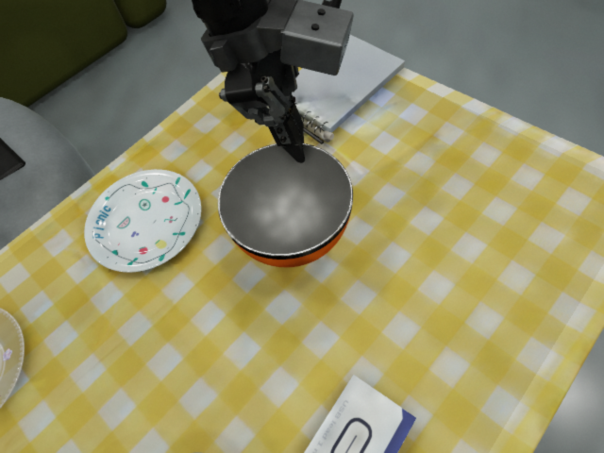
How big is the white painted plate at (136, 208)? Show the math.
Physical size ≈ 14.1 cm
Opposite edges: (100, 263), (185, 177)
Size in pixels = √((185 − 100)² + (263 − 177)²) = 121 px
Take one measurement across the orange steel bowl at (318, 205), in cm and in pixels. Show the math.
Physical size ≈ 12.3 cm
Opposite edges: (218, 205), (352, 205)
Size in pixels = 352 − 218 = 134 px
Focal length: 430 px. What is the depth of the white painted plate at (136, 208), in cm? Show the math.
Distance = focal length × physical size ÷ size in pixels = 430 × 14.1 ÷ 121 = 50.1 cm
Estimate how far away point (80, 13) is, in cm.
114.8
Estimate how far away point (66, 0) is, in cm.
110.5
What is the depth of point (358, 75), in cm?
60.1
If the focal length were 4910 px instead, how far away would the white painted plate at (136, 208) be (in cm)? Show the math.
Distance = focal length × physical size ÷ size in pixels = 4910 × 14.1 ÷ 121 = 572.2 cm
